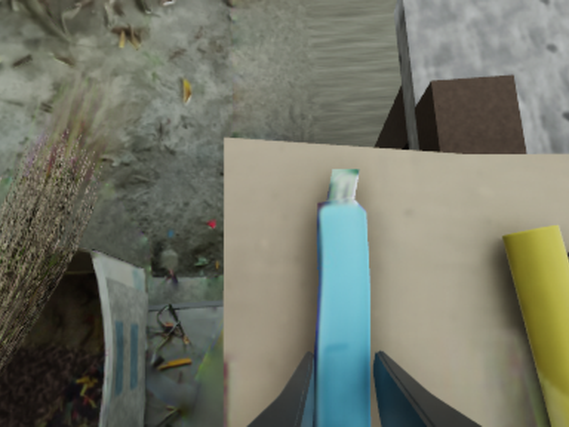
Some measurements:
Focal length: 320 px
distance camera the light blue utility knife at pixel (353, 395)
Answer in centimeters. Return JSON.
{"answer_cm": 10.8}
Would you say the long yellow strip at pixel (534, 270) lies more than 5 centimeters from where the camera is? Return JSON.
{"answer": true}
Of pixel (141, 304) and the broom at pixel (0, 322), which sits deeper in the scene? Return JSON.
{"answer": "pixel (141, 304)"}
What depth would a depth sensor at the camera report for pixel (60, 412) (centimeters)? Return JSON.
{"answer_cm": 86.2}
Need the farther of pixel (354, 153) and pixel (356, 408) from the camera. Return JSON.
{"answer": "pixel (354, 153)"}
